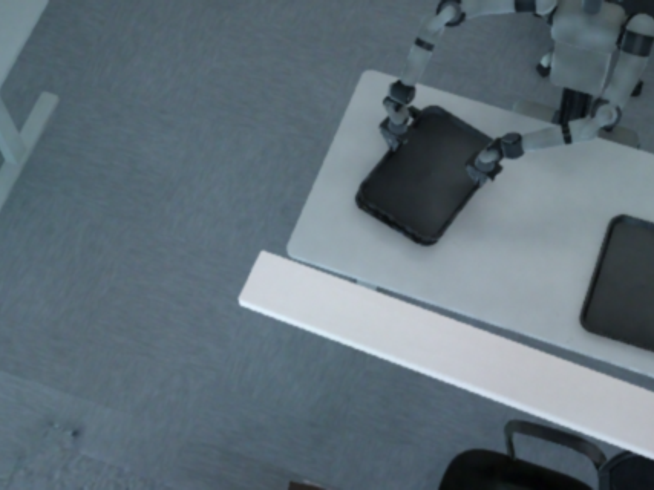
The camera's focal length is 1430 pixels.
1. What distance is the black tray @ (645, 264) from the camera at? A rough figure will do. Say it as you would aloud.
four hundred thirty-seven centimetres
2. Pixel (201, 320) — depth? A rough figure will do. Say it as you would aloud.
five hundred seventeen centimetres
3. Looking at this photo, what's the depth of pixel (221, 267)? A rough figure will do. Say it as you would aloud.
five hundred twenty-six centimetres
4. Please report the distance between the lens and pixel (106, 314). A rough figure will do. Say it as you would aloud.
five hundred twenty centimetres
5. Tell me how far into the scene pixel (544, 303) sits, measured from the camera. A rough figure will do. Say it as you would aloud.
four hundred thirty-four centimetres
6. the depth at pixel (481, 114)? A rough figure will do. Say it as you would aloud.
four hundred sixty-four centimetres
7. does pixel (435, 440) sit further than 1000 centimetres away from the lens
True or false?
false
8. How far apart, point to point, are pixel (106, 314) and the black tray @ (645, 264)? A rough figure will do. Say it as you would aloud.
one hundred ninety-eight centimetres
